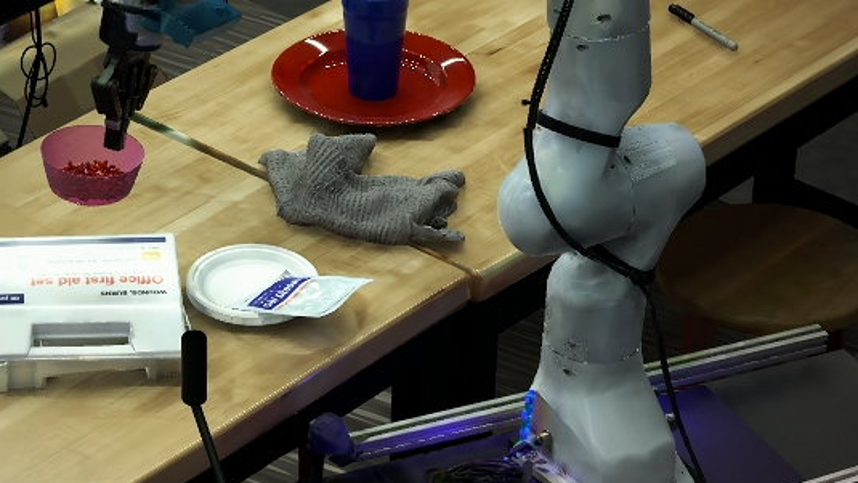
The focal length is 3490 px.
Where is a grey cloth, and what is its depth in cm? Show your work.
Position in the image: (323, 196)
Opposite edges: (266, 176), (457, 198)
Span in pixels = √((457 − 266)² + (198 − 176)²) = 192 px
Actual span ≈ 23.6 cm
Distance from the camera = focal length × actual span ÷ span in pixels = 3490 × 23.6 ÷ 192 = 429.0 cm
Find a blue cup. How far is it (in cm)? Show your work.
Position in the image: (374, 32)
Opposite edges: (344, 50), (402, 50)
Span in pixels = 402 − 344 = 58 px
Actual span ≈ 7.2 cm
Distance from the camera = focal length × actual span ÷ span in pixels = 3490 × 7.2 ÷ 58 = 433.2 cm
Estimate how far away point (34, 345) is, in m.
3.88
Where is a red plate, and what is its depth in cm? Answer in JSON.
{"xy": [310, 79], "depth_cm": 448.2}
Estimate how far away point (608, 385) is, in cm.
388.0
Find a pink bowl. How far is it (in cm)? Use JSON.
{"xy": [72, 146], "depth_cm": 404.1}
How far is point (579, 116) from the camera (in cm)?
372.2
